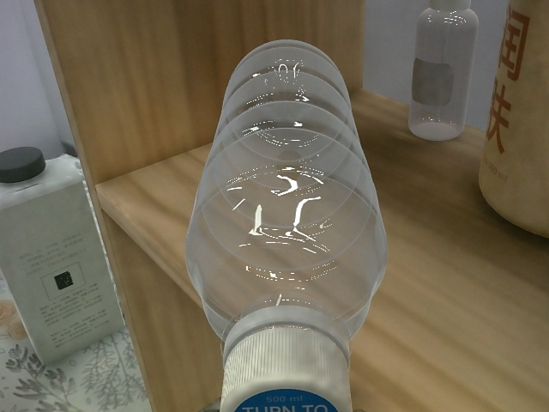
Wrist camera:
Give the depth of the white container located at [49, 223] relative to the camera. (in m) around 0.411 metres
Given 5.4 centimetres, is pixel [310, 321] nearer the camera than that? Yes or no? no
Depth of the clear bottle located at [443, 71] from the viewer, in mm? around 281 millimetres
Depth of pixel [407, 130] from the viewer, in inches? around 12.6 inches
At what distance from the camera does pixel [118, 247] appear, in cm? around 31.1 centimetres
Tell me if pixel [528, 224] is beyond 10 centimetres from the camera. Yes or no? yes
